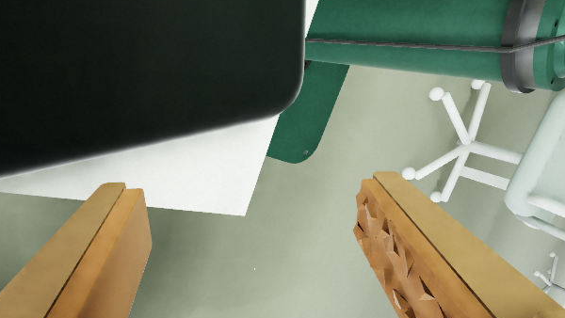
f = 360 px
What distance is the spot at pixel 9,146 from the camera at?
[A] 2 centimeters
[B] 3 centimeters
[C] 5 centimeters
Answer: [C]
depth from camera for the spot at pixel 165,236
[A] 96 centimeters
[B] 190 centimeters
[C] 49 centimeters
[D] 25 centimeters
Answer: [A]
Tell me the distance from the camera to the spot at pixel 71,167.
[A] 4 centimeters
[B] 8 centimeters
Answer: [B]
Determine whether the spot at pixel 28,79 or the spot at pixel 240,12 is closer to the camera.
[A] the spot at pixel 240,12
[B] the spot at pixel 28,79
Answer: [B]
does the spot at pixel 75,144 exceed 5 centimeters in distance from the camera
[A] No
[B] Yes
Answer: [B]
